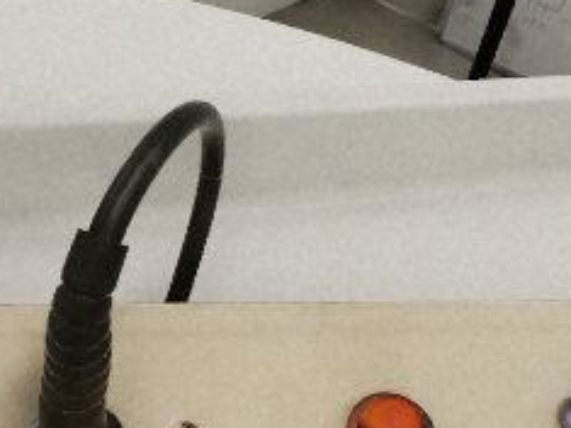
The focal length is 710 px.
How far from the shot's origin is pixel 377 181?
203 mm

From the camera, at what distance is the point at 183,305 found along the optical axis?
5.03 inches

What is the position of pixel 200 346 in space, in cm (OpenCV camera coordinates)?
(-1.4, 2.3, 12.2)

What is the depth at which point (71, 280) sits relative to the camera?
0.282 feet

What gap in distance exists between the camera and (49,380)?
9.3cm

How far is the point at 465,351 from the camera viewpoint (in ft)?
0.420

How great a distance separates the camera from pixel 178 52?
10.14 inches

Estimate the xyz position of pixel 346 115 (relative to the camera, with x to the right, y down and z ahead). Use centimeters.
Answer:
(1.7, -2.6, 19.2)

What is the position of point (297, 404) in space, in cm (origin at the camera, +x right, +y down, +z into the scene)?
(0.2, 3.1, 11.6)

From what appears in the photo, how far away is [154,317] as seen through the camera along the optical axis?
12.5 centimetres

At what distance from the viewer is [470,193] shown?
0.211m

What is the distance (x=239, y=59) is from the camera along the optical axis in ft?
0.852
